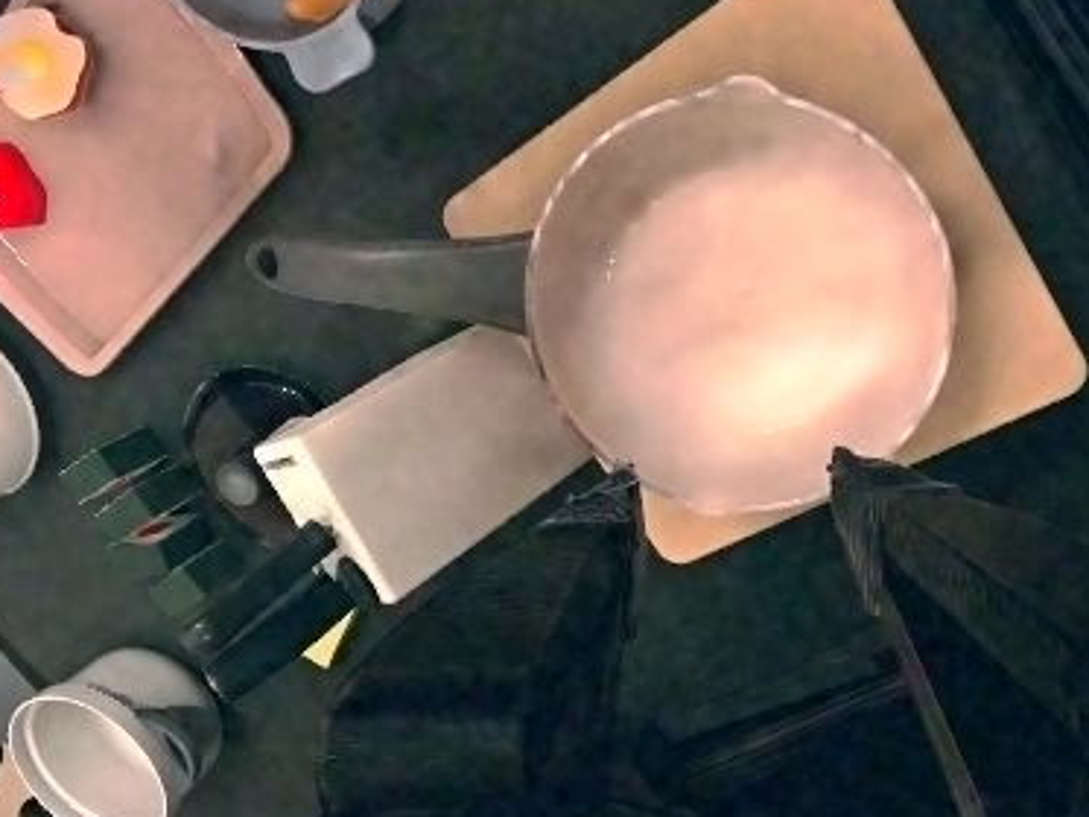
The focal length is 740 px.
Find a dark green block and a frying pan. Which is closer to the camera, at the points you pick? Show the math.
Dark green block: pixel (138, 450), depth: about 43.3 cm
Frying pan: pixel (801, 334), depth: about 22.5 cm
Depths: 22.5 < 43.3
Closer to the camera: frying pan
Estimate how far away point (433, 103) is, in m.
0.35
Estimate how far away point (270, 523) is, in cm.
43.0
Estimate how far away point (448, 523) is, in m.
0.28
